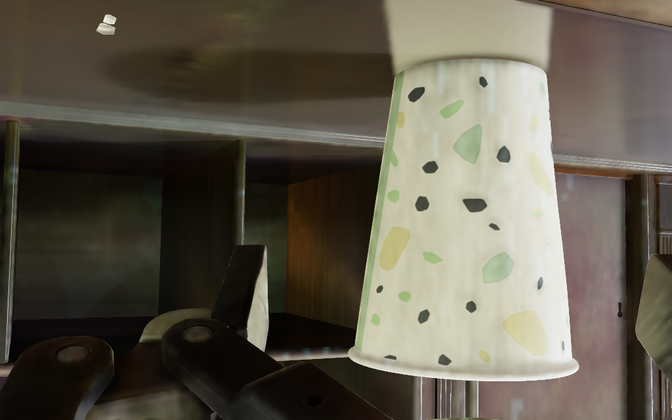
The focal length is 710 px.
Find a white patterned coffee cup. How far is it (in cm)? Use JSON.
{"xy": [463, 217], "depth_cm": 24.2}
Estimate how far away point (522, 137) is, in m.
0.25
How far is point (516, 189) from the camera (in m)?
0.24
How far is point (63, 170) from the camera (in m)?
0.59
